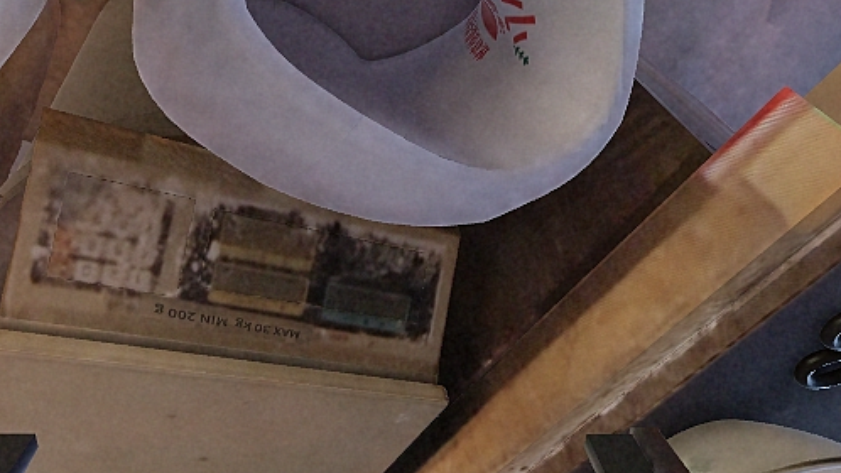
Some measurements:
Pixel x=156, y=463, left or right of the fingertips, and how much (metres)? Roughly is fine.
left by 0.14 m
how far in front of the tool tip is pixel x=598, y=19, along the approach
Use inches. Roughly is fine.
12 in
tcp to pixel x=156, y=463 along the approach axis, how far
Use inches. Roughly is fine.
11 in
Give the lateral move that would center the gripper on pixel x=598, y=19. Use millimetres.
right by 149 mm
